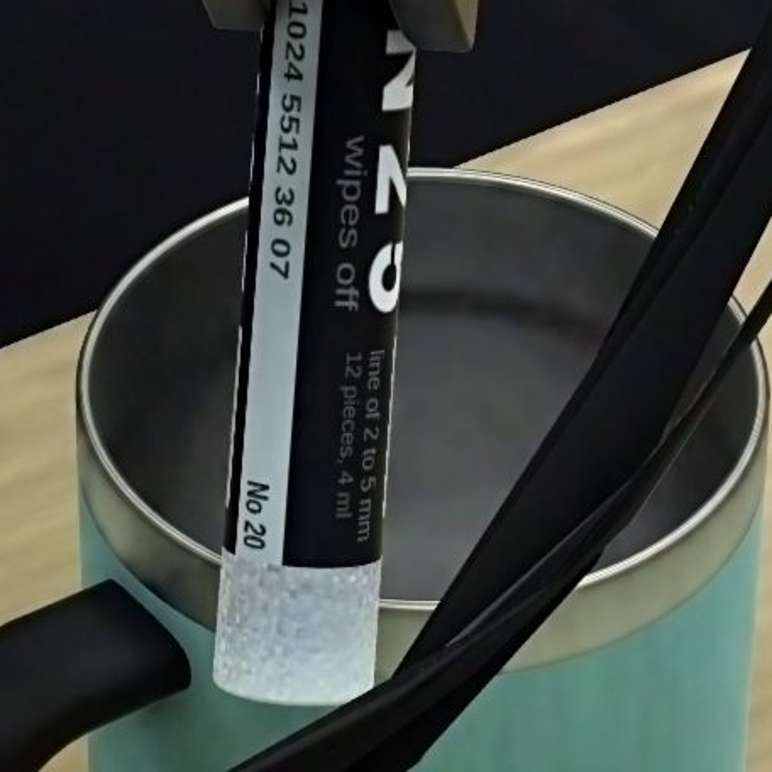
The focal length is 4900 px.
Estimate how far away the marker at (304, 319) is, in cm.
56.2
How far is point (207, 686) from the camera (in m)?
0.613
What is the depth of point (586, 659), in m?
0.605
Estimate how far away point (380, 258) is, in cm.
54.7
